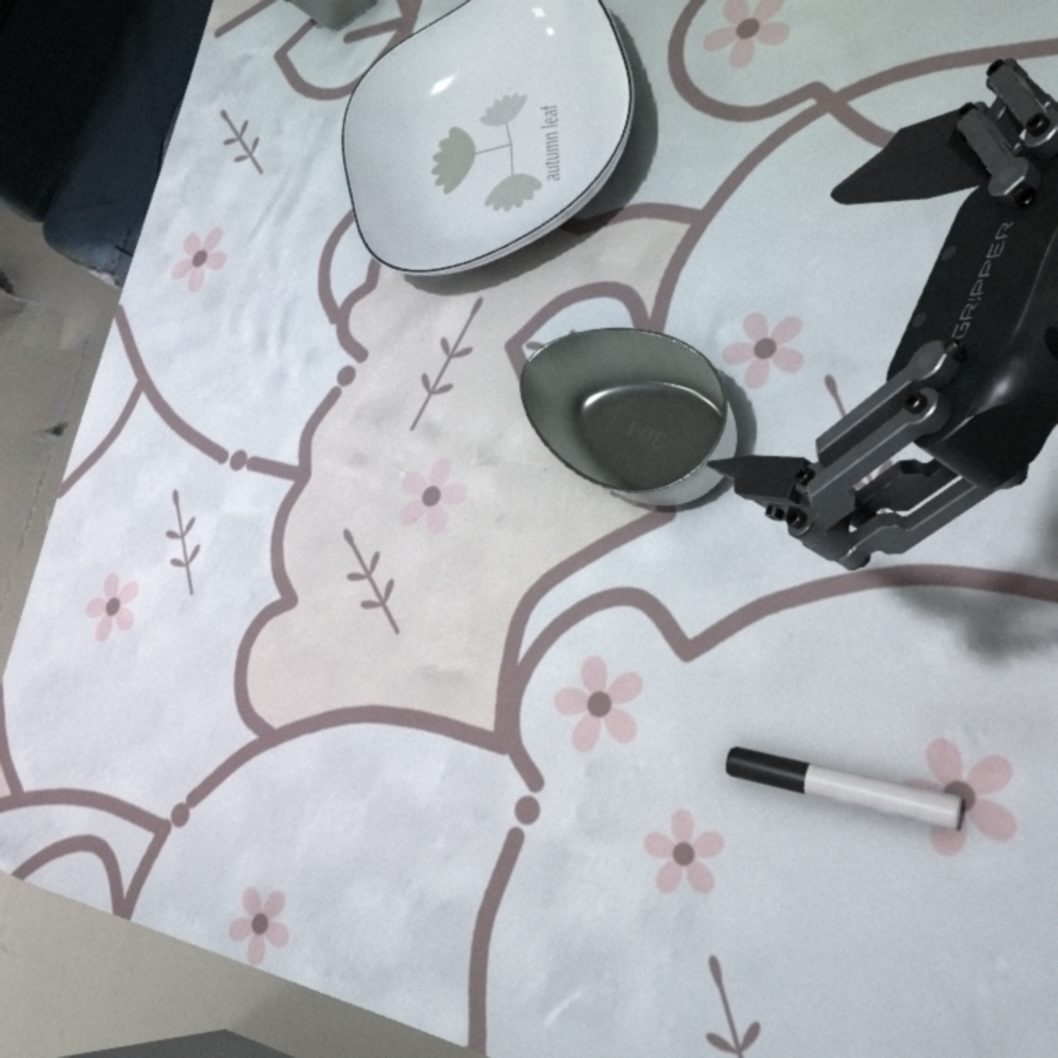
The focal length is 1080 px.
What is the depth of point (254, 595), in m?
0.649
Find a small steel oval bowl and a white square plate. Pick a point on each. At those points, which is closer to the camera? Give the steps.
Small steel oval bowl: at (595, 385), depth ≈ 58.0 cm
White square plate: at (447, 145), depth ≈ 68.0 cm
Comparison: 58.0 < 68.0
Answer: small steel oval bowl
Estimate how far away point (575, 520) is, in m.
0.568
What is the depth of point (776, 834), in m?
0.479
